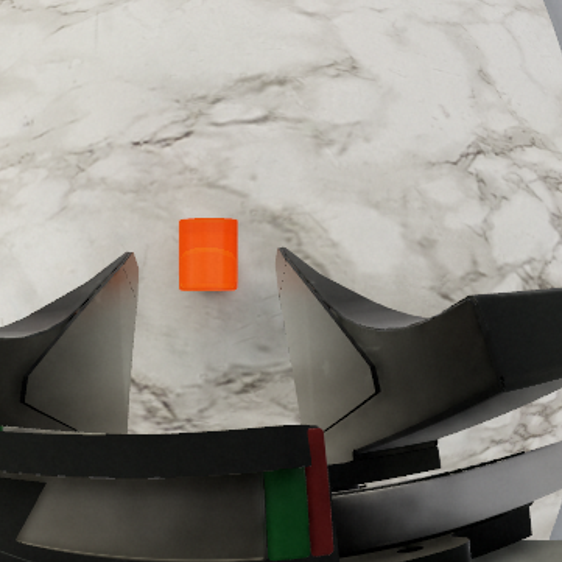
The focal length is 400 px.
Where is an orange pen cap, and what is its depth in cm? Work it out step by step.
Pixel: (207, 273)
Edges: (208, 217), (208, 291)
Size in the image = 291 - 217 = 74 px
Actual size ≈ 3.1 cm
Depth = focal length · actual size / size in the image = 400 · 3.1 / 74 = 16.8 cm
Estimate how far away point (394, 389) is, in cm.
5.4
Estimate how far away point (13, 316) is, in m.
0.181
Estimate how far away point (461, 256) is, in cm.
18.1
